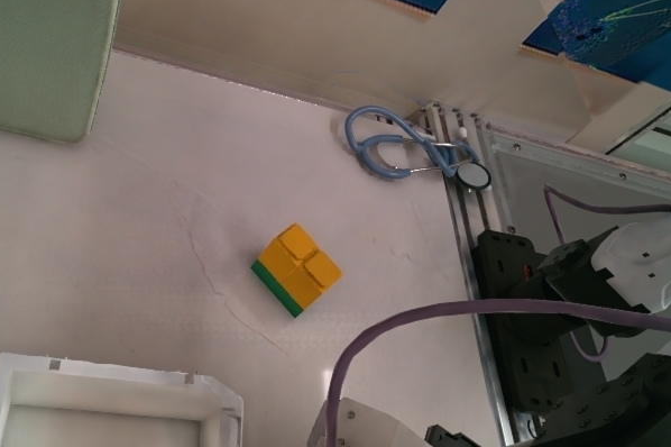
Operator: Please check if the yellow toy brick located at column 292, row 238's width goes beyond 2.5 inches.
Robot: no
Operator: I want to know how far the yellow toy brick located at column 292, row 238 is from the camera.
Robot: approx. 20.5 inches
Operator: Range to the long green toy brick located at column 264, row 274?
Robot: approx. 21.8 inches
